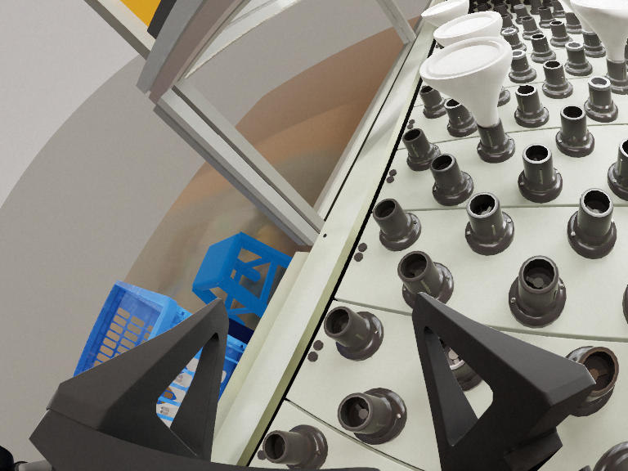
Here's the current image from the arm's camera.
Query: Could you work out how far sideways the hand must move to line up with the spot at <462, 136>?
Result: 9.5 inches to the right
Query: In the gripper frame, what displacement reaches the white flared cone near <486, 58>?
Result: 7.5 inches to the right, 5.8 inches up and 8.1 inches forward
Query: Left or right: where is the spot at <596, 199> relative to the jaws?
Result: right
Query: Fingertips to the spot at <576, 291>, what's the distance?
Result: 9.8 inches
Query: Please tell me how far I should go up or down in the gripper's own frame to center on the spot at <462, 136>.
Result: 1.5 inches up
